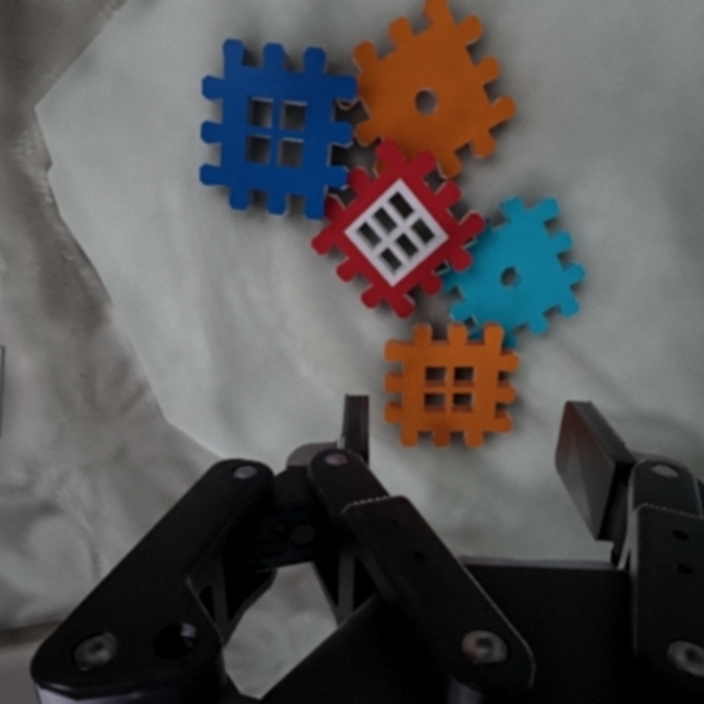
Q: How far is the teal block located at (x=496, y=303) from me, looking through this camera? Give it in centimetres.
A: Approx. 21.2 cm
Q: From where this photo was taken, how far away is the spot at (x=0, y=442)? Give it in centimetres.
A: Approx. 21.9 cm
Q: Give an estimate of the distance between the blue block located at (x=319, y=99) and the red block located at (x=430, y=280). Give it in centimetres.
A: Approx. 6.6 cm
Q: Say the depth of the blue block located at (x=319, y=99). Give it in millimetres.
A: Approx. 185 mm
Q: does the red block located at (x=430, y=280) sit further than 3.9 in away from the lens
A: Yes
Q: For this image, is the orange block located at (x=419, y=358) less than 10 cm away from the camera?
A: No
